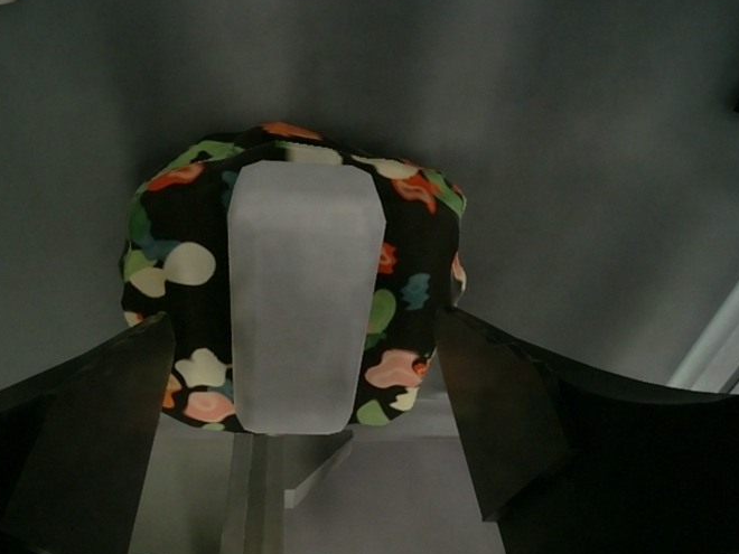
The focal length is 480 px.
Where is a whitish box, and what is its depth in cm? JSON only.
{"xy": [337, 229], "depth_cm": 11.6}
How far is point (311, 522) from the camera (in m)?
0.257
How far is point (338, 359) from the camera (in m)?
0.140
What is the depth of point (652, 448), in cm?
6.2
